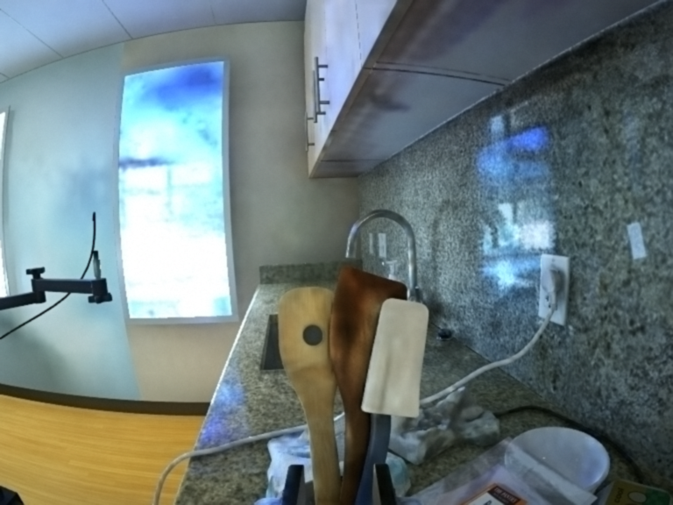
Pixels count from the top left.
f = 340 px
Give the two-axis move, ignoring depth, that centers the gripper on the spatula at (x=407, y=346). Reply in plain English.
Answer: Lining the jaws up with the spatula at (x=407, y=346) requires a translation of 5.8 cm right and 4.2 cm up.
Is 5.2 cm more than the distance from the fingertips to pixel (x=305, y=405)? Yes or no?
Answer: No.
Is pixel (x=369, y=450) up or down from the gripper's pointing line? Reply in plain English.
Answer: For pointing at pixel (x=369, y=450), the required vertical shift in the end effector's frame is down.
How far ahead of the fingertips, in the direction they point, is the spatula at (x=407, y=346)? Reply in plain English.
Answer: The forward distance from the fingertips along the tool axis to the spatula at (x=407, y=346) is 12.1 cm.
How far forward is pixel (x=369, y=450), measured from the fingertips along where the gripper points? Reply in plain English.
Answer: Depth-wise, along the approach, pixel (x=369, y=450) lies in front of the fingers by 8.7 cm.
